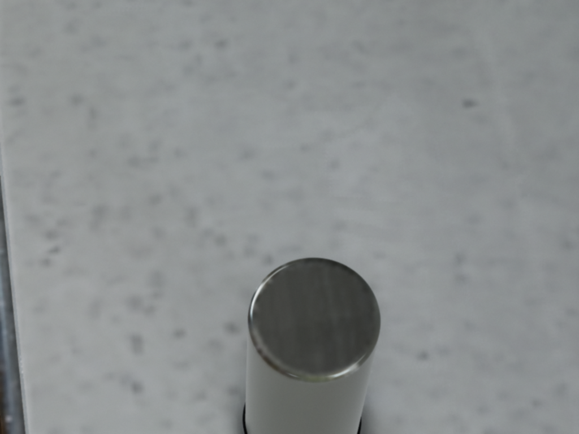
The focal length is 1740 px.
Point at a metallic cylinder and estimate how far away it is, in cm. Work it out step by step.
Location: (322, 365)
Edges: (247, 344), (375, 350)
Span in pixels = √((375 - 247)² + (350 - 344)²) = 128 px
Physical span ≈ 3.0 cm
Distance from the camera = focal length × physical span / span in pixels = 1740 × 3.0 / 128 = 40.8 cm
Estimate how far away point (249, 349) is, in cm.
41.7
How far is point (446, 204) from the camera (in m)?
0.511
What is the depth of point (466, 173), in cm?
51.5
